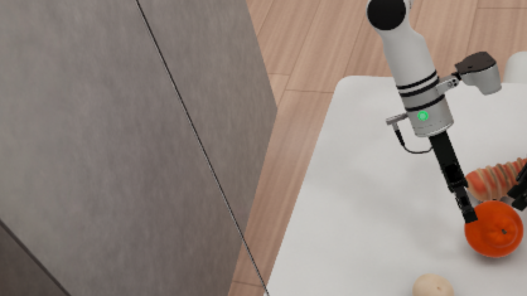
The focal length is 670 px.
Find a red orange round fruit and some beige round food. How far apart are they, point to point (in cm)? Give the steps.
Red orange round fruit: pixel (493, 241), depth ≈ 100.6 cm
Beige round food: pixel (439, 289), depth ≈ 99.7 cm
Gap in the image plane ≈ 10.9 cm
Depth gap = 100.6 - 99.7 = 0.9 cm
Distance = √(gap in the image plane² + depth gap²) = √(10.9² + 0.9²) = 10.9 cm
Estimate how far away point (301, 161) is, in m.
2.247
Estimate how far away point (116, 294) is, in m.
1.389
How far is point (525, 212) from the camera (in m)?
1.091
